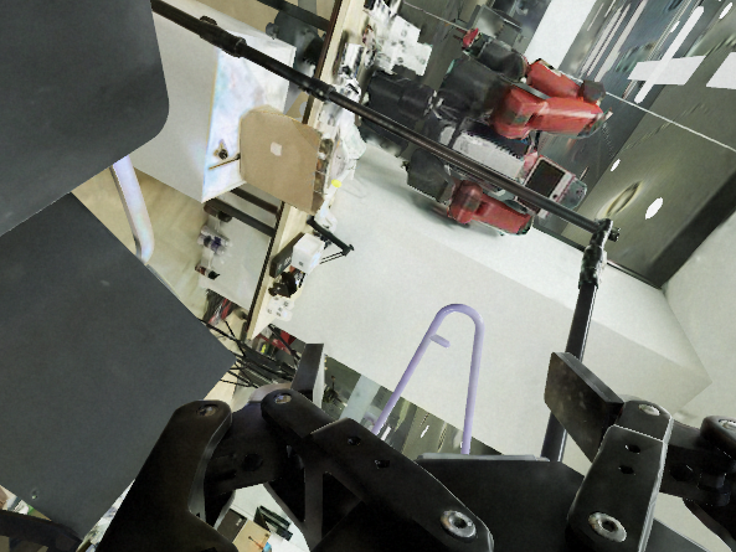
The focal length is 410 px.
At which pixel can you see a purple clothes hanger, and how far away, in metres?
(474, 377), 0.327 metres

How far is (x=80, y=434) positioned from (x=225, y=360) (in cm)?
31.7

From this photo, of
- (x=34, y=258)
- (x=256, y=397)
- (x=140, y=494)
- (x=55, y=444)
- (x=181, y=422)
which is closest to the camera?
(x=140, y=494)

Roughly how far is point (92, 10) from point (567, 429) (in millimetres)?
707

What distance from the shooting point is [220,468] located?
0.11m

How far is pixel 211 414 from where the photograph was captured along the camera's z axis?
10.3cm

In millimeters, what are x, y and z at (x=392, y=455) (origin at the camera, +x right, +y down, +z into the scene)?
(5, 36, 84)

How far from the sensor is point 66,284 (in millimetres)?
841

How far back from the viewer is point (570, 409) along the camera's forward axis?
139 millimetres

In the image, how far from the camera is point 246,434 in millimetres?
104

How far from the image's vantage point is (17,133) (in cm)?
53.3

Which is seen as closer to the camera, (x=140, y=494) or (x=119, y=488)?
(x=140, y=494)

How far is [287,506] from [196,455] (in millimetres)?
30

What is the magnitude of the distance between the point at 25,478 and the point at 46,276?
366mm

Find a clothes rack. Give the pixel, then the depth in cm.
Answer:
[576,340], 51.9 cm

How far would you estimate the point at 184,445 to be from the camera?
92mm

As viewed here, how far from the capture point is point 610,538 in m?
0.07

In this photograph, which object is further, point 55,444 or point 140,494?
point 55,444

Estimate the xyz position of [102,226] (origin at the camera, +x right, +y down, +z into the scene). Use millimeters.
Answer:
(-582, -109, 917)
